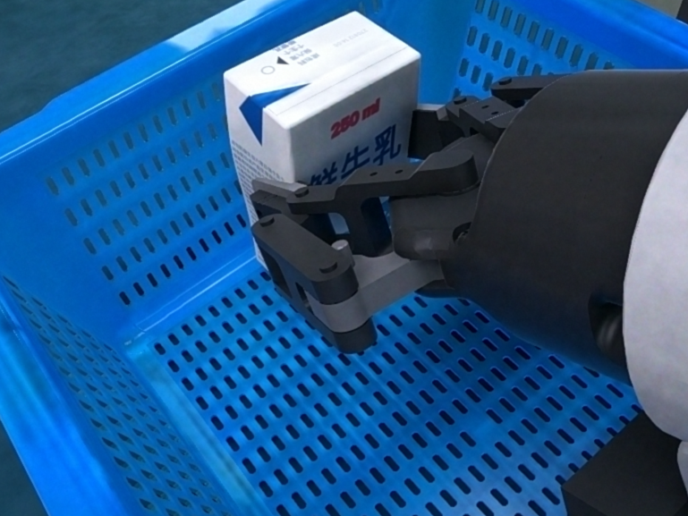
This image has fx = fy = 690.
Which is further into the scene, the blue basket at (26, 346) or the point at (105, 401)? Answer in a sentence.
Of the blue basket at (26, 346) and the point at (105, 401), the camera is farther from the point at (105, 401).

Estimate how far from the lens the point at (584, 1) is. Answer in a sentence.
From where the picture was taken, the point at (584, 1) is about 277 mm away.

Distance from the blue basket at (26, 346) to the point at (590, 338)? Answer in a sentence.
distance from the point at (590, 338) to the blue basket at (26, 346) is roughly 154 mm

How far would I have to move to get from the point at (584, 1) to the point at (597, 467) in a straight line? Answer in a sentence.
The Euclidean distance from the point at (584, 1) to the point at (597, 467) measures 185 mm.

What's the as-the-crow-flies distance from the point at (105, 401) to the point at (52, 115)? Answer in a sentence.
The direct distance between the point at (105, 401) and the point at (52, 115) works out to 110 mm.

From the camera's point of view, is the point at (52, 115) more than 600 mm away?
nope

